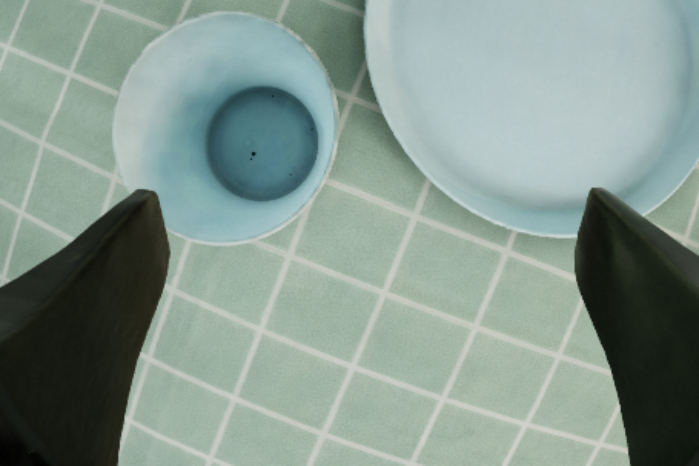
lateral gap from the gripper to the blue plate near (606, 85): 11.9 cm to the right.
the blue cup near (248, 166) camera distance: 24.8 cm.
measured fingertip distance to the spot at (653, 202): 16.9 cm.
tool tip to the blue plate near (606, 85) along axis: 12.7 cm.
the blue cup near (248, 166) left/right from fingers: 5.2 cm to the left.
the spot at (321, 320) left-right relation to gripper: Left.
